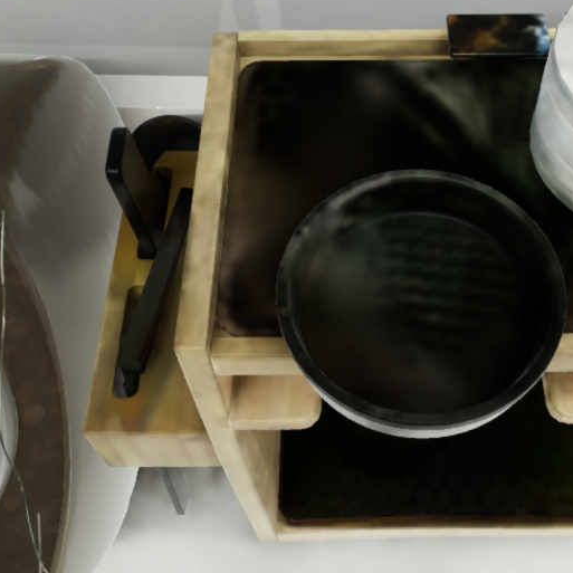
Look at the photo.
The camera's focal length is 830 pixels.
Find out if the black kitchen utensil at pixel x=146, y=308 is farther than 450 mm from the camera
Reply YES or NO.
NO
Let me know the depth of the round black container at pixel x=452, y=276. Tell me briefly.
Around 215 mm.
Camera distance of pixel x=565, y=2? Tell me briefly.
Approximately 329 mm.
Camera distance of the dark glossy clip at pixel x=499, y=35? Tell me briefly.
Its depth is about 251 mm.
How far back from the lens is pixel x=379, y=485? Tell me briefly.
Approximately 376 mm.
